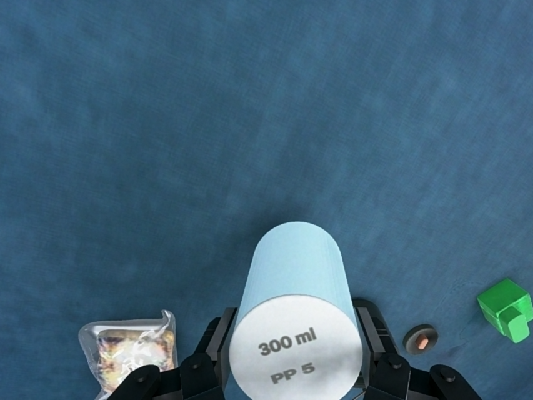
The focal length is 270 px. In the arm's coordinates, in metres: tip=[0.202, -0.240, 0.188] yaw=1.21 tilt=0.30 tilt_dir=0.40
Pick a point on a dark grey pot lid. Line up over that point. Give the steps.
Dark grey pot lid: pixel (412, 344)
Going straight down, the gripper lands at: (269, 213)
Gap right in the picture ≈ 0.217 m
Gap up in the picture ≈ -0.249 m
Picture right, in the arm's axes = (cos(yaw), sin(yaw)) = (cos(1.21), sin(1.21)) = (0.353, 0.936)
Picture up, in the arm's axes = (-sin(yaw), cos(yaw)) = (-0.936, 0.353)
Move = gap right × picture right + gap up × picture up = 0.217 × (0.353, 0.936) + (-0.249) × (-0.936, 0.353) = (0.310, 0.115) m
New position = tip + move = (0.202, -0.240) + (0.310, 0.115) = (0.512, -0.125) m
Length of the move = √(0.310² + 0.115²) = 0.331 m
Lined up before moving (within 0.02 m)? 0.331 ≥ 0.02, so no
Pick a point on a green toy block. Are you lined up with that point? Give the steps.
Green toy block: pixel (508, 314)
Going straight down, the gripper lands at: (269, 213)
Gap right in the picture ≈ 0.329 m
Gap up in the picture ≈ -0.169 m
Picture right, in the arm's axes = (cos(yaw), sin(yaw)) = (cos(1.21), sin(1.21)) = (0.353, 0.936)
Picture up, in the arm's axes = (-sin(yaw), cos(yaw)) = (-0.936, 0.353)
Move = gap right × picture right + gap up × picture up = 0.329 × (0.353, 0.936) + (-0.169) × (-0.936, 0.353) = (0.274, 0.248) m
New position = tip + move = (0.202, -0.240) + (0.274, 0.248) = (0.476, 0.008) m
Length of the move = √(0.274² + 0.248²) = 0.370 m
Lined up (within 0.02 m)? 0.370 ≥ 0.02, so no
